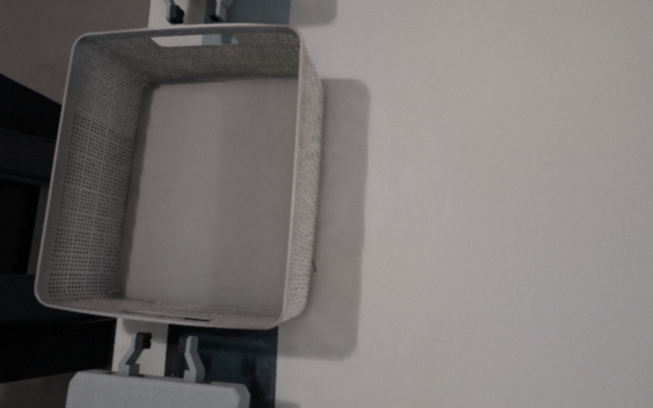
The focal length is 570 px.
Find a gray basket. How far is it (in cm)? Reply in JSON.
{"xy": [198, 235], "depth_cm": 74.0}
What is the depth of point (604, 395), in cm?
60.2
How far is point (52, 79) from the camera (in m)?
1.79
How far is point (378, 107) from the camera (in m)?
0.72
